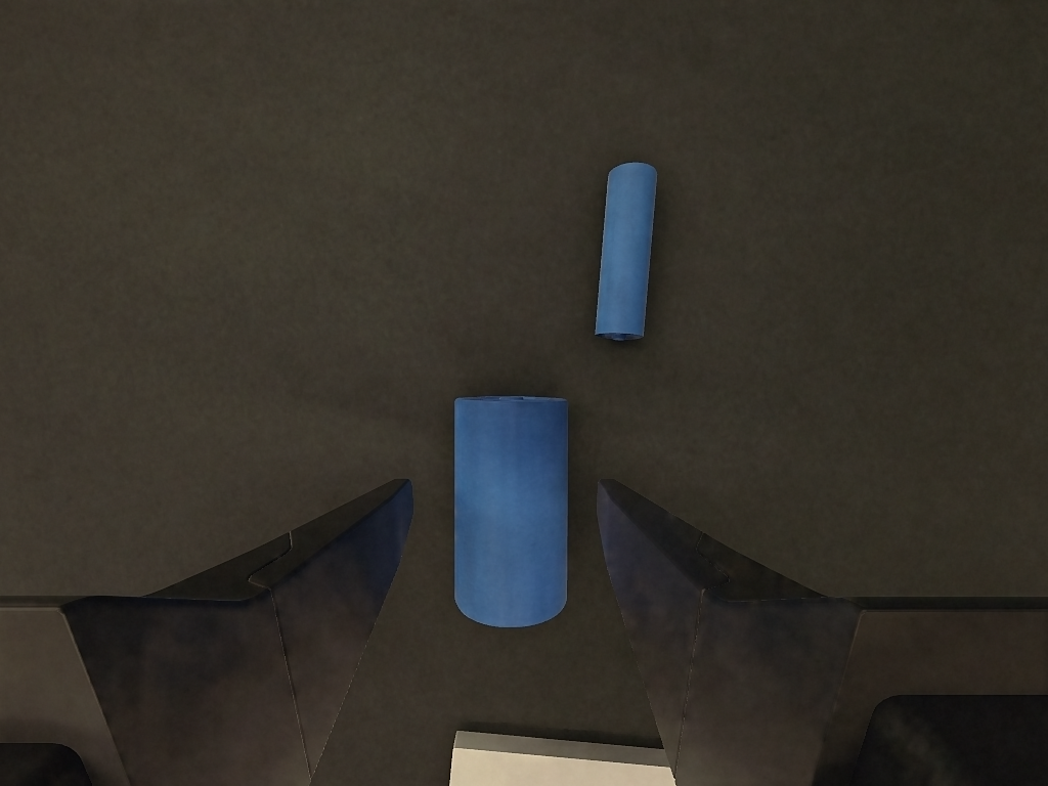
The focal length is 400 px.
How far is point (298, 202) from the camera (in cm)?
12.9
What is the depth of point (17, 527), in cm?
13.3
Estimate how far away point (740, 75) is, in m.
0.13
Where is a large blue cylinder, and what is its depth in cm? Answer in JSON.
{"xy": [531, 582], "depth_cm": 10.1}
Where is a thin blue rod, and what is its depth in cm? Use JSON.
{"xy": [627, 258], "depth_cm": 11.6}
